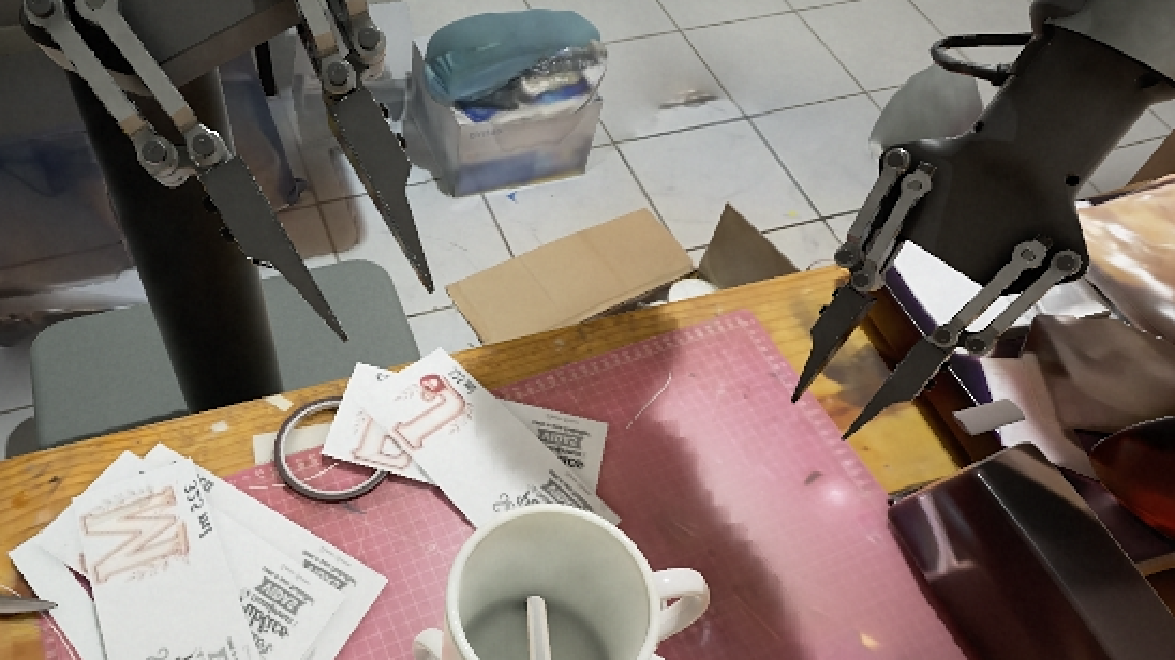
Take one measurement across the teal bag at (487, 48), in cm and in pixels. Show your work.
Physical span ≈ 30.6 cm
Opposite edges: (424, 81), (565, 10)
Apparent span = √((565 − 424)² + (81 − 10)²) = 158 px
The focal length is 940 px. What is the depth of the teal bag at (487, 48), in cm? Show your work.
Distance = focal length × physical span / apparent span = 940 × 30.6 / 158 = 182.1 cm
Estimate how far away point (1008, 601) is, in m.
0.63
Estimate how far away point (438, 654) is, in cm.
55.2
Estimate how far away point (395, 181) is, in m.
0.27
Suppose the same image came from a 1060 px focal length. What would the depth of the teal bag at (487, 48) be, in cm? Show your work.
Distance = focal length × physical span / apparent span = 1060 × 30.6 / 158 = 205.3 cm
